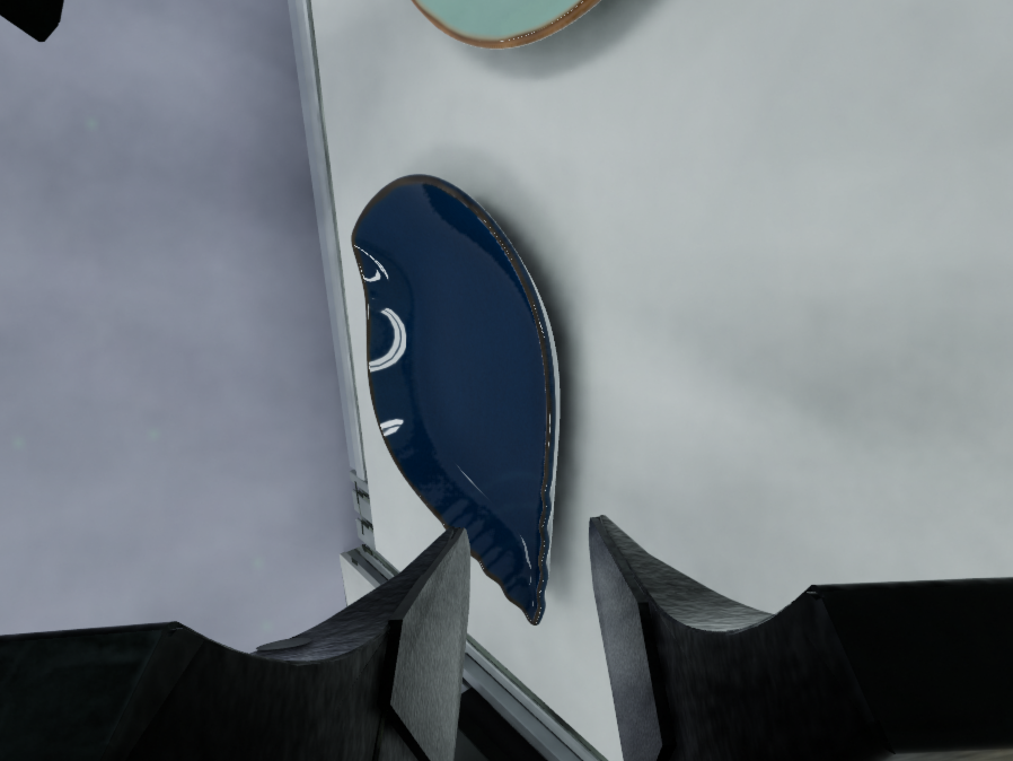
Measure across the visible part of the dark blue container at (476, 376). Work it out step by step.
True span ≈ 18.7 cm
Edge pixels: (439, 177), (488, 576)
Span in the image = √((488 - 439)² + (576 - 177)²) = 402 px
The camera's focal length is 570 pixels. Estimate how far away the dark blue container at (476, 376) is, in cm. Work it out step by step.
Depth = focal length · true span / span in the image = 570 · 18.7 / 402 = 26.5 cm
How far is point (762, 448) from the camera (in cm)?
19.3
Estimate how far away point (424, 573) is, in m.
0.113
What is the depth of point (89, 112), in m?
0.328
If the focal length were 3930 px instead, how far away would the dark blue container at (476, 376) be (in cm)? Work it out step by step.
Depth = focal length · true span / span in the image = 3930 · 18.7 / 402 = 182.8 cm
